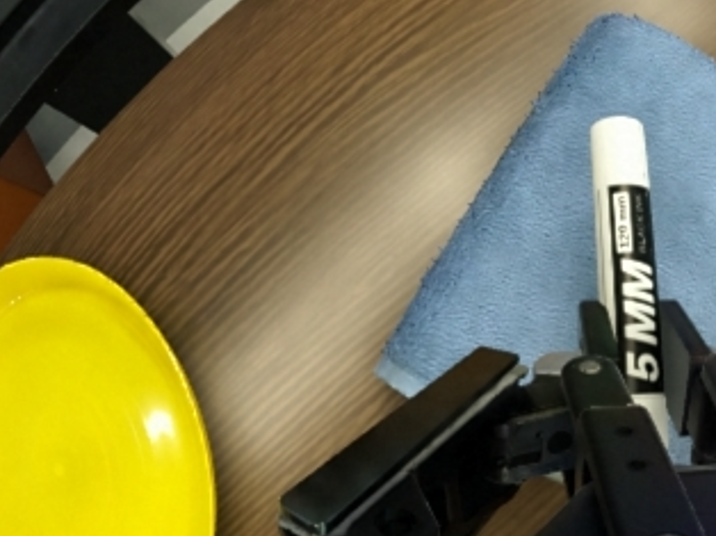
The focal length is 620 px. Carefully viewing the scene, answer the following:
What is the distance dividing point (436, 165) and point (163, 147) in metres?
0.127

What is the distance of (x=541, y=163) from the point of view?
207 millimetres

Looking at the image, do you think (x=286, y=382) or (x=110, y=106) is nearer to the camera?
(x=286, y=382)

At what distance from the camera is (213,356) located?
0.827 feet

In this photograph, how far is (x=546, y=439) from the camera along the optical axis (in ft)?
0.375

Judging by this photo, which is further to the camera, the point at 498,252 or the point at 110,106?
the point at 110,106

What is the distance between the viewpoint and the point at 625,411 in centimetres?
9.2

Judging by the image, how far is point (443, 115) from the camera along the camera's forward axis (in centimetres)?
24.5

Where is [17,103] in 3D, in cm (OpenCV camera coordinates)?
(-16.8, -7.8, 26.6)

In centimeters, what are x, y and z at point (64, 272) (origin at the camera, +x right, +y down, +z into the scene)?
(-13.4, 0.0, 26.2)

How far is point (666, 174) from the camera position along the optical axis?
0.196 meters

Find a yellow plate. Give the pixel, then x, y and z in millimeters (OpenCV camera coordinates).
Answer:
[67,470], at (-138, 86, 256)

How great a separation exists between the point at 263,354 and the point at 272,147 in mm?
85

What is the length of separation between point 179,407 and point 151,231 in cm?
7.6

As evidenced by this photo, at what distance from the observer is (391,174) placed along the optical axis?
0.808 ft

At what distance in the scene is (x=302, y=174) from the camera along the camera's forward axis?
256mm

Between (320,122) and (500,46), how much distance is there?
81 millimetres
